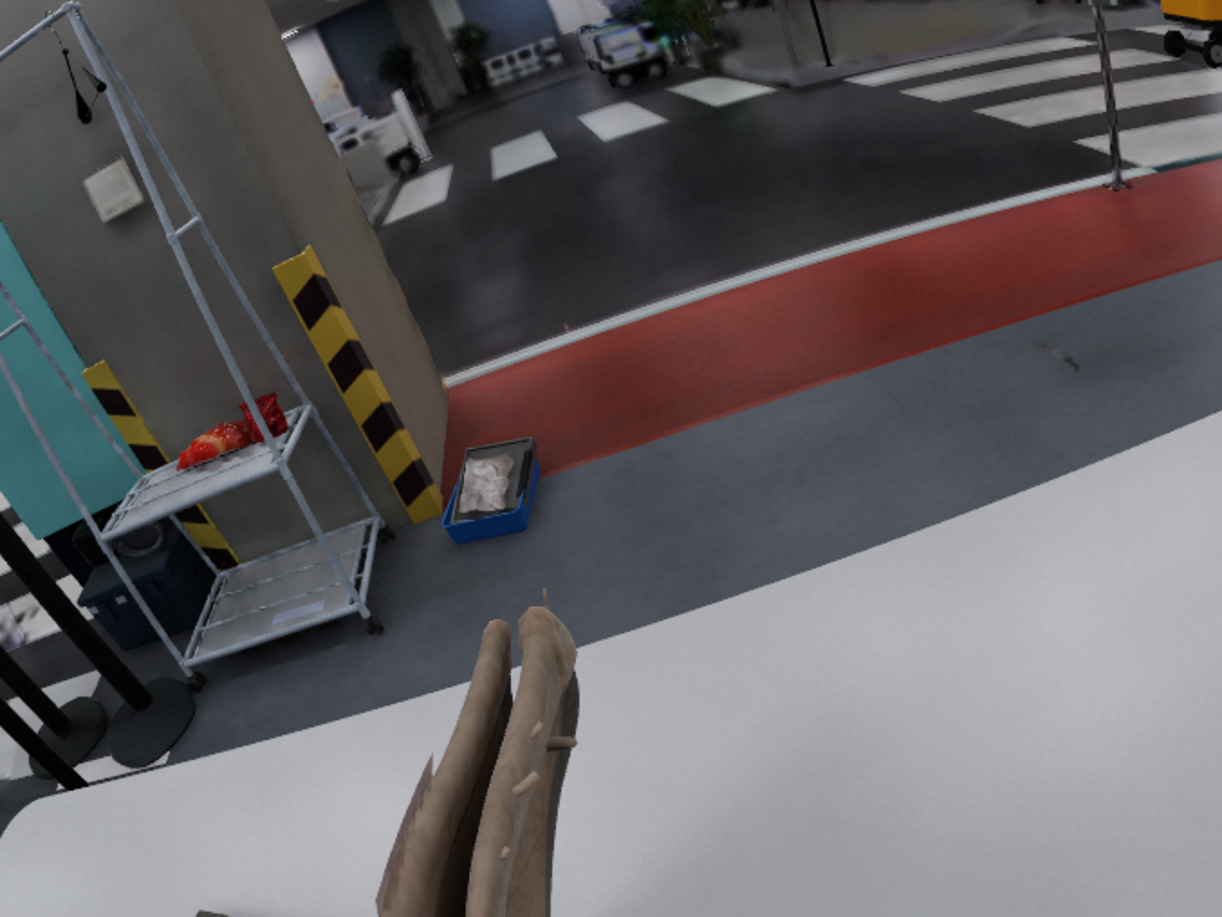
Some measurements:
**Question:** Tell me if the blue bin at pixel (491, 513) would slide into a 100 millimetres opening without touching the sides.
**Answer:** no

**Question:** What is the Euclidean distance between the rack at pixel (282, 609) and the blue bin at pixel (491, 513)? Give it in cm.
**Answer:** 58.2 centimetres

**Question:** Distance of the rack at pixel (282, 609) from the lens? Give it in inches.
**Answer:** 77.6 inches

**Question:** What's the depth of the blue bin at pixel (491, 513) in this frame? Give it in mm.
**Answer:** 2011 millimetres

